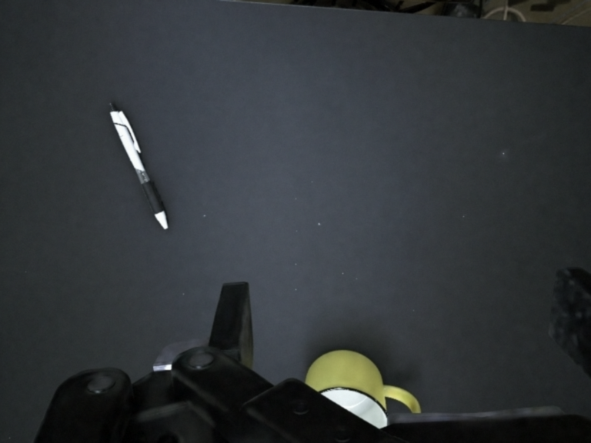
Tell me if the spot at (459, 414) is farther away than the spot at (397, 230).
no

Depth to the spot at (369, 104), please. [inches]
approx. 21.1 inches

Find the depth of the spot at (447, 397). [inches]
approx. 24.5 inches

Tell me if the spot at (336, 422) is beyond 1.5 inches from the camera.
yes

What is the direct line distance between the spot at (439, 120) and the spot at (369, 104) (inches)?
approx. 2.7 inches

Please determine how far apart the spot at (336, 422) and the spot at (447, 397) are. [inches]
approx. 23.1 inches

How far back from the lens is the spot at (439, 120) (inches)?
approx. 21.0 inches

